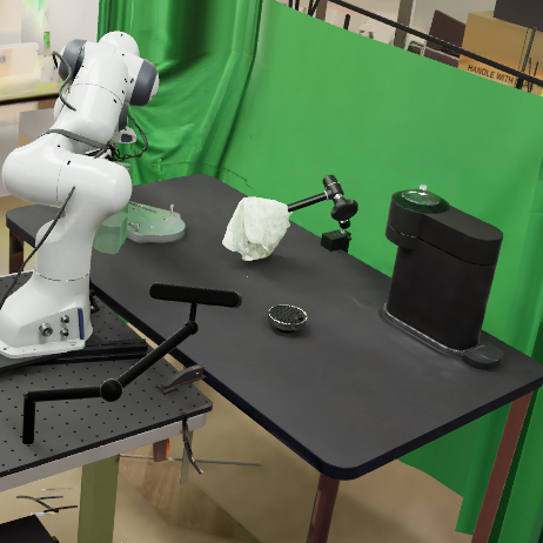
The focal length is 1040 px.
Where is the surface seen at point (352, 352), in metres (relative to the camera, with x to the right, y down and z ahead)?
(0.180, 0.179, 2.332)

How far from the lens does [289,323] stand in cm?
233.8

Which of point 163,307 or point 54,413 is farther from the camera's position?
point 163,307

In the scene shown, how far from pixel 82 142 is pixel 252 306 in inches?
24.18

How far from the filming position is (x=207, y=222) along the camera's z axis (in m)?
2.85

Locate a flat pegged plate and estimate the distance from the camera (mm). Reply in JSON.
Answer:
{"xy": [153, 218], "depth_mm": 2782}

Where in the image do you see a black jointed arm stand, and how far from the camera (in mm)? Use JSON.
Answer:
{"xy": [342, 213], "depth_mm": 2573}

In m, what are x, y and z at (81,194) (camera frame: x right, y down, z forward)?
(-0.363, -0.147, 1.991)

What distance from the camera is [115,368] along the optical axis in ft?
7.01

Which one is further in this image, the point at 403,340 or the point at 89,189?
the point at 403,340

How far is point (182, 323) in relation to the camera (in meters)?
2.35

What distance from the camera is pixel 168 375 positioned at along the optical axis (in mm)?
2135

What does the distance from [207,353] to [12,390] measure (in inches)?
16.88

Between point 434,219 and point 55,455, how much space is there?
0.97 m

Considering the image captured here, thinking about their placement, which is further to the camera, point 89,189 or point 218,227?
point 218,227

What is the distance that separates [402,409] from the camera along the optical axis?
7.055 feet

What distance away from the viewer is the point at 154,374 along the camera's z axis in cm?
213.3

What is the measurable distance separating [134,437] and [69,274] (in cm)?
35.7

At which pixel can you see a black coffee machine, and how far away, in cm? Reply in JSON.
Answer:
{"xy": [457, 281], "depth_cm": 230.5}

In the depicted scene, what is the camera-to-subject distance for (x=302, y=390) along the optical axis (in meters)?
2.17
